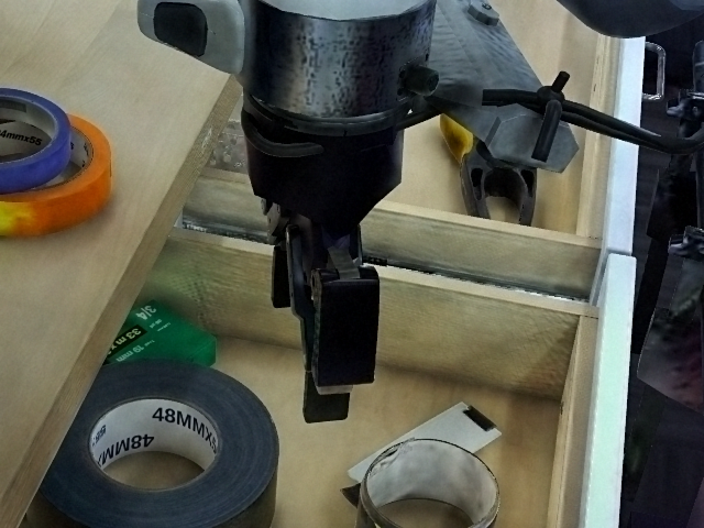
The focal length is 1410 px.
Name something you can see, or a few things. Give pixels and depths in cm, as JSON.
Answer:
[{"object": "blue tape roll", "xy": [55, 161], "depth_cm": 83.3}, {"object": "orange tape roll", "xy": [23, 210], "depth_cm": 82.1}]

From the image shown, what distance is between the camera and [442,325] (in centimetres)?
96.3

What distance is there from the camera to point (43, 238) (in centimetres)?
83.3

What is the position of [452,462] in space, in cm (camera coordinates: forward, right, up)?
(86.7, 6.2, -12.2)

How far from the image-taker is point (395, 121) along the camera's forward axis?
0.618 metres

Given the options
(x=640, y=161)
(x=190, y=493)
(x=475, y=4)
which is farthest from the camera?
(x=640, y=161)

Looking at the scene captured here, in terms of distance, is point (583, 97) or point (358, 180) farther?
point (583, 97)

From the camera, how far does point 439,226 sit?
1.011 m

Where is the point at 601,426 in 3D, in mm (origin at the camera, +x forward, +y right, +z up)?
(816, 144, -94)

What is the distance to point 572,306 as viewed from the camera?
94.1cm

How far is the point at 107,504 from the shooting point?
80.9 centimetres

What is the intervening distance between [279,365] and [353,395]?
0.190ft

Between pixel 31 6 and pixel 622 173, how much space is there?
1.499ft

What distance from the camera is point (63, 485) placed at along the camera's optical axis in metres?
0.817

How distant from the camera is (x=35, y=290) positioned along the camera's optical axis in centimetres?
79.4

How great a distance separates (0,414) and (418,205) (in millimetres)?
514

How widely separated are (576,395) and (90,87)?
15.40 inches
